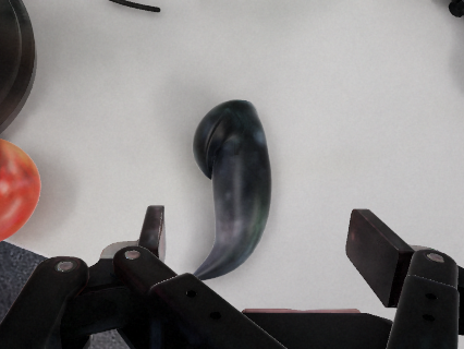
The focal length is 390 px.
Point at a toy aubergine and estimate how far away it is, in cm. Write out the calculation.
Pixel: (231, 148)
Edges: (231, 100), (232, 271)
Size in the image = sqrt((232 - 231)^2 + (271 - 100)^2) = 171 px
Actual size ≈ 11.2 cm
Depth = focal length * actual size / size in the image = 390 * 11.2 / 171 = 25.5 cm
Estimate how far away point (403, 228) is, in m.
0.315
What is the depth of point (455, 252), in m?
0.322
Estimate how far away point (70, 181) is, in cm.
26.0
